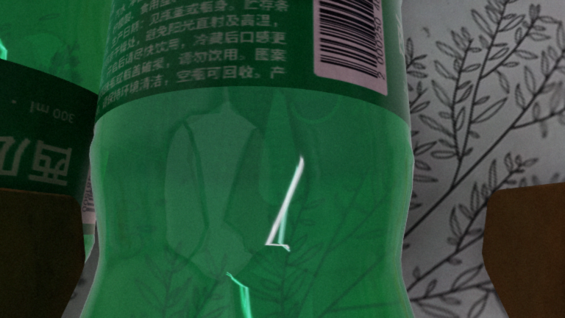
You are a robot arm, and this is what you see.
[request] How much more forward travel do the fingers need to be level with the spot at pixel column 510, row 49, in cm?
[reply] approx. 4.5 cm
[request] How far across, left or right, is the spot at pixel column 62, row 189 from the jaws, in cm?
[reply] left by 4.5 cm
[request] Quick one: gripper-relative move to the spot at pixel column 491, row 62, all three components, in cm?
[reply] right by 5.6 cm; up by 3.0 cm; forward by 4.5 cm
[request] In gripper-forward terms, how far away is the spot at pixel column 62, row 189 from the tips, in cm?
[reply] approx. 0.9 cm
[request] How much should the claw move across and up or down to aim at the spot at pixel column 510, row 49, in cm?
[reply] right by 6.1 cm; up by 3.3 cm
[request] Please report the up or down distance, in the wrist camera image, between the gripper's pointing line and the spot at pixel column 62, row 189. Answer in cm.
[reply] up by 0.6 cm
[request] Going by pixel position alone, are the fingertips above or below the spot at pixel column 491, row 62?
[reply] below
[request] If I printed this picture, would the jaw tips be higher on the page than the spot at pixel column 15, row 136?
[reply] no
